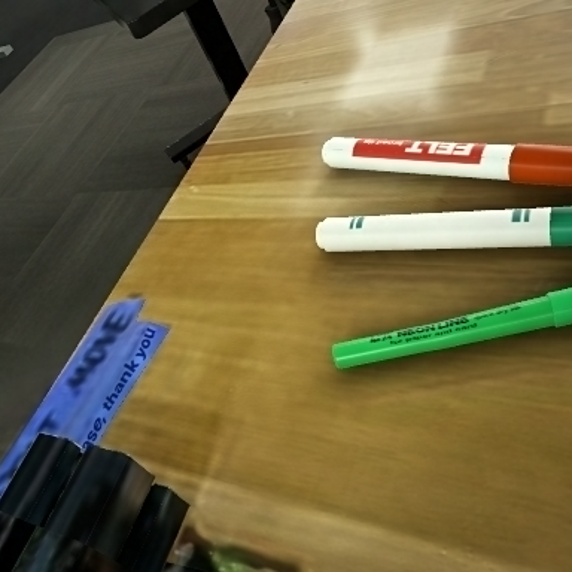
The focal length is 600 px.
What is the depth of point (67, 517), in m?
0.178
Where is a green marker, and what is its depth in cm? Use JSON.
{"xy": [428, 334], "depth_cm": 20.8}
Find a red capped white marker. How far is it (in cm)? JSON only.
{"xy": [461, 160], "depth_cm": 25.3}
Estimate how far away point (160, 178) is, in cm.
191.5
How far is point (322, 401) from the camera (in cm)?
22.0
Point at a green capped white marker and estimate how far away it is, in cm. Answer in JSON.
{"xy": [388, 236], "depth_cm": 24.3}
